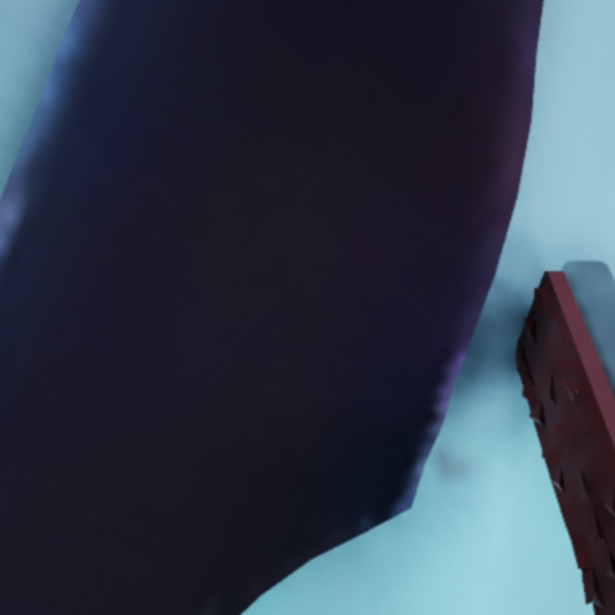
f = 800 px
1. Where along the depth axis is the dark purple strip at (x=290, y=0), counting from the camera?
7.5 cm
2. Where along the depth axis is the spot at (x=391, y=604), counting from the camera?
12.2 cm
3. Where along the depth axis is the spot at (x=510, y=542), counting from the camera?
12.0 cm
4. Where along the depth axis is the spot at (x=174, y=239), counting from the camera?
8.3 cm
5. Where along the depth axis is the spot at (x=261, y=109), counting from the camera?
7.9 cm
6. Where along the depth axis is the spot at (x=529, y=81), counting from the camera?
7.5 cm
7. What is the depth value of the spot at (x=34, y=451)?
8.5 cm
